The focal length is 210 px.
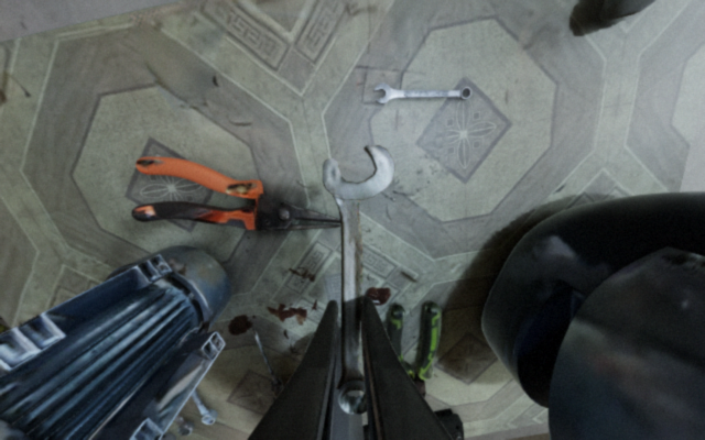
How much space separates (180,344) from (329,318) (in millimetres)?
237

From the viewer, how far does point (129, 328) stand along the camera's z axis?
172mm

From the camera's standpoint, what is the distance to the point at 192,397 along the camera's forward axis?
0.336m

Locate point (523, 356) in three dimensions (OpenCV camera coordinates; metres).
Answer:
(0.185, 0.148, 0.224)

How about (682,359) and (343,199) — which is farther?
(682,359)

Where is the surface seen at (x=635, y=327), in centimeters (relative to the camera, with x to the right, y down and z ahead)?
(19.3, 7.3, 14.2)

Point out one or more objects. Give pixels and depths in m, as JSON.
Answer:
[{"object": "silver combination wrench", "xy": [389, 96], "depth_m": 0.226}, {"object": "orange handled pliers", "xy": [280, 217], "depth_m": 0.248}]

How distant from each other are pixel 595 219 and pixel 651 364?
0.127 m

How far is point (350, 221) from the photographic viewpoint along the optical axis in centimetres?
8.8

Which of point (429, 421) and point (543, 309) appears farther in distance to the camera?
point (543, 309)

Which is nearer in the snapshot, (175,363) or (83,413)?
(83,413)

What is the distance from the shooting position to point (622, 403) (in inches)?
5.30

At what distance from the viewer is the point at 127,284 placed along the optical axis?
0.168 metres

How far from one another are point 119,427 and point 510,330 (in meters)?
0.360

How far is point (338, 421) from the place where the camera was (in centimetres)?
19.3

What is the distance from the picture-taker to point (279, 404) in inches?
1.91

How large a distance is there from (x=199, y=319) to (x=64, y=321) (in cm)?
11.1

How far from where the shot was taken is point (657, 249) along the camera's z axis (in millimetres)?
154
